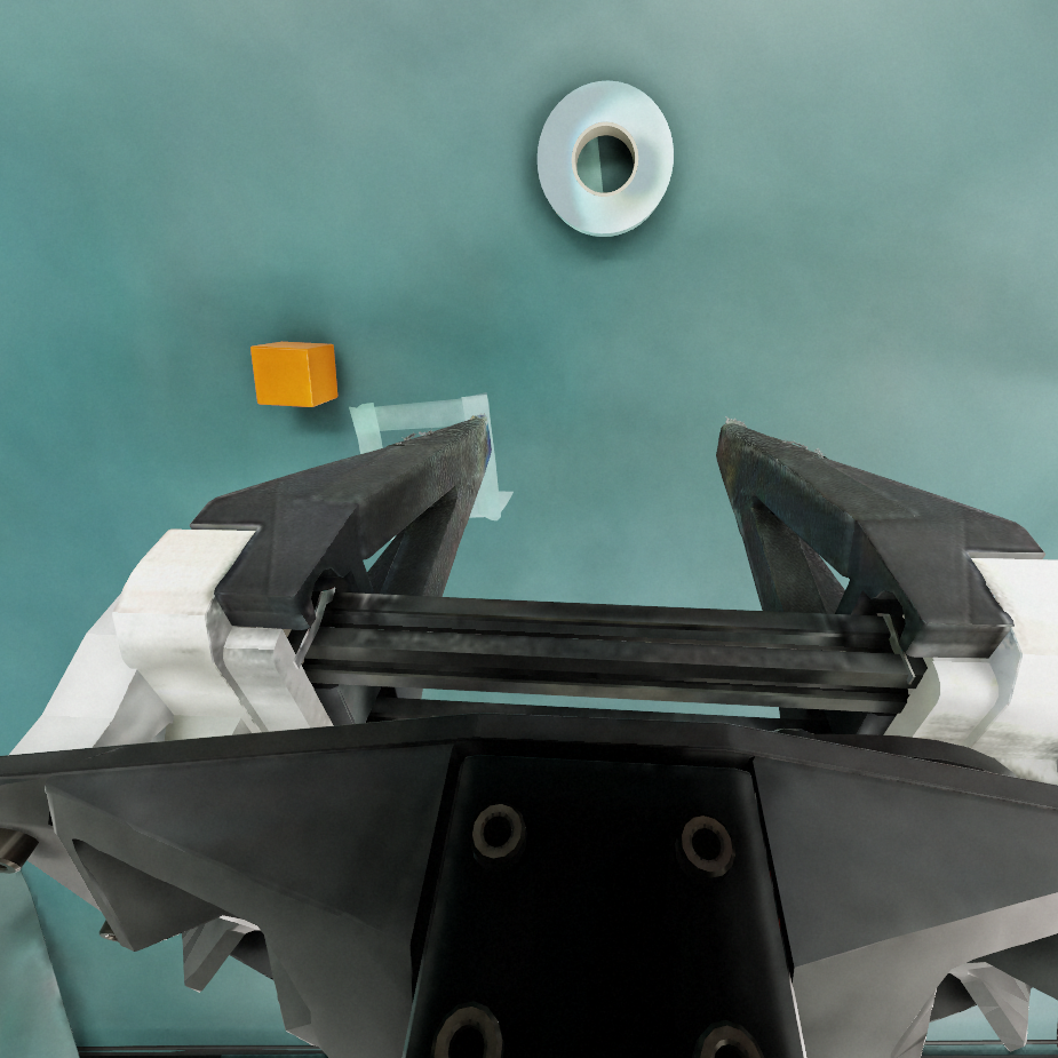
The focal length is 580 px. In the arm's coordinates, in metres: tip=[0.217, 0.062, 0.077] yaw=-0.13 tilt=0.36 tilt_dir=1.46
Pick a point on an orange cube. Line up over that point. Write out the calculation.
Orange cube: at (294, 363)
Where the gripper would land: (604, 384)
Gap right in the picture: about -0.130 m
Gap up in the picture: about 0.009 m
Picture right, in the arm's axes = (cos(yaw), sin(yaw)) = (cos(-0.13), sin(-0.13)) = (0.992, -0.130)
Picture up, in the arm's axes = (-sin(yaw), cos(yaw)) = (0.130, 0.992)
Move = gap right * picture right + gap up * picture up = -0.130 * (0.992, -0.130) + 0.009 * (0.130, 0.992) = (-0.128, 0.026) m
Goal = tip + move = (0.217, 0.062) + (-0.128, 0.026) = (0.089, 0.088) m
Length of the move = sqrt((-0.128)^2 + 0.026^2) = 0.131 m
Lined up to begin with (within 0.02 m)? 0.131 >= 0.02, so no
